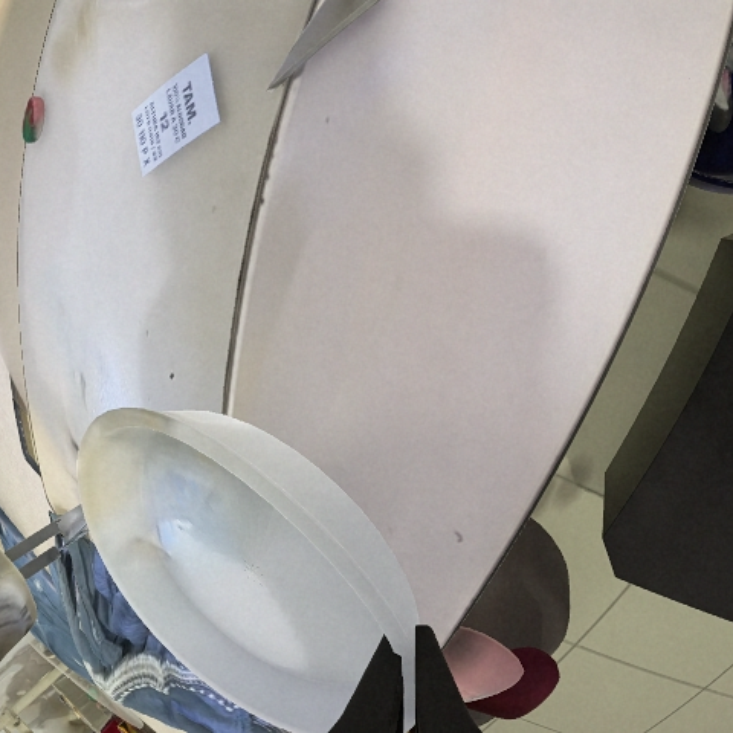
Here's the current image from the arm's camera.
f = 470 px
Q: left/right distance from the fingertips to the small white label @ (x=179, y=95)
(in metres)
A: 0.075 meters left
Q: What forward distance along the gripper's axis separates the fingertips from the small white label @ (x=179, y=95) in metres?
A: 0.075 meters
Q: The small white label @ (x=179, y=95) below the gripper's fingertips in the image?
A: no
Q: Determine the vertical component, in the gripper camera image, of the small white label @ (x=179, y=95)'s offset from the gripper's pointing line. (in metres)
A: 0.131 meters up
